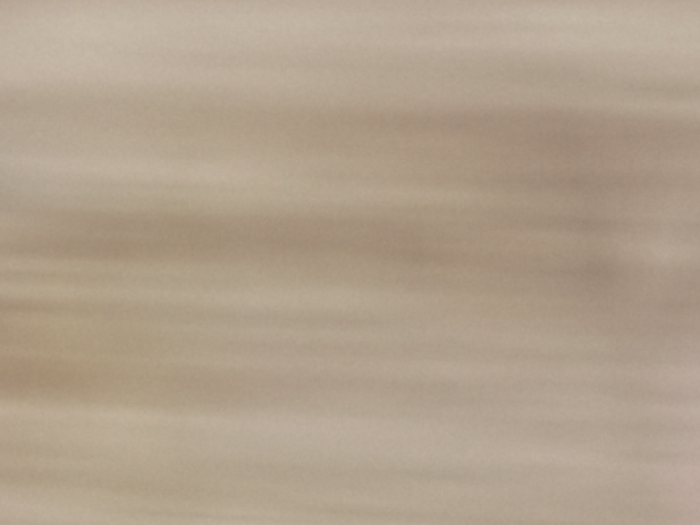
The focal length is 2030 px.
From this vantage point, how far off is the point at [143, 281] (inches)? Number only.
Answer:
8.9
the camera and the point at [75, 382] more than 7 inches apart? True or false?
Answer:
true
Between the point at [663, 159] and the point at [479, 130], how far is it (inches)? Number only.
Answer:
0.7
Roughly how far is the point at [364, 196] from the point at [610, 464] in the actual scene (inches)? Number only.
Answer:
1.7
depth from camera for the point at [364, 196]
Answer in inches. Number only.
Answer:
8.4
